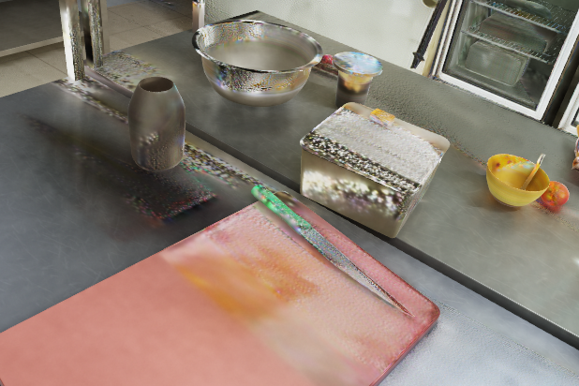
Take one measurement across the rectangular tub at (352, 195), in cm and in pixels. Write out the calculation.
True span ≈ 19.9 cm
Opposite edges: (299, 188), (420, 199)
Span in pixels = √((420 - 299)² + (199 - 188)²) = 121 px
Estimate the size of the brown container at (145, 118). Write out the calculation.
True span ≈ 15.8 cm
Opposite edges: (156, 76), (156, 170)
Span in pixels = 170 - 76 = 94 px
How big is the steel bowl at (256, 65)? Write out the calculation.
True span ≈ 23.7 cm
Opposite edges: (202, 63), (317, 63)
Span in pixels = 317 - 202 = 115 px
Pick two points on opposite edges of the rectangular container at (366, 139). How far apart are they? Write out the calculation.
True span ≈ 20.2 cm
Opposite edges: (324, 120), (432, 169)
Span in pixels = √((432 - 324)² + (169 - 120)²) = 119 px
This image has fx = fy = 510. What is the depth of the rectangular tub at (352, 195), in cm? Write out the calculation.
Depth = focal length × true span / span in pixels = 510 × 19.9 / 121 = 83.9 cm
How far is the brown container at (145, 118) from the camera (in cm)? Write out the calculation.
Depth = focal length × true span / span in pixels = 510 × 15.8 / 94 = 85.7 cm
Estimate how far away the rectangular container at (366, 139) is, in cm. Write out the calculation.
Depth = focal length × true span / span in pixels = 510 × 20.2 / 119 = 86.6 cm
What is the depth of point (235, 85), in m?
1.027
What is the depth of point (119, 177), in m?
0.850
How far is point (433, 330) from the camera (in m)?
0.688
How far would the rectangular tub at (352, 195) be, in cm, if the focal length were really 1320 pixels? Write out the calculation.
Depth = focal length × true span / span in pixels = 1320 × 19.9 / 121 = 217.1 cm
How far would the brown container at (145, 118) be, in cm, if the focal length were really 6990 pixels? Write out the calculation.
Depth = focal length × true span / span in pixels = 6990 × 15.8 / 94 = 1174.9 cm
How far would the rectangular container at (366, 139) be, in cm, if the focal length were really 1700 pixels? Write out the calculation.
Depth = focal length × true span / span in pixels = 1700 × 20.2 / 119 = 288.6 cm
